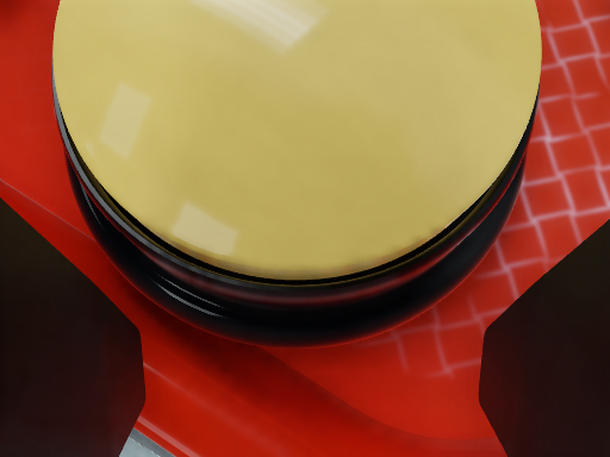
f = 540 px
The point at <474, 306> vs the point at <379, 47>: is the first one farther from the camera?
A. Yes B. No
A
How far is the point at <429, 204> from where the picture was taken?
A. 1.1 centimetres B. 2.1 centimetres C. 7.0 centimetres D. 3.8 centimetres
C
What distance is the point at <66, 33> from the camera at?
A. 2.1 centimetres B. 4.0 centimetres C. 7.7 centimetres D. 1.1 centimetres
C
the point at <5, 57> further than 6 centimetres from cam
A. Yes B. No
A
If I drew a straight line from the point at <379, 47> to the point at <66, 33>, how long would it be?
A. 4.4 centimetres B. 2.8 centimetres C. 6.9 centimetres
A
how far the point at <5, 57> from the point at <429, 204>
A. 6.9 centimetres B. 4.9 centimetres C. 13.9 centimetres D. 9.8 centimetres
D
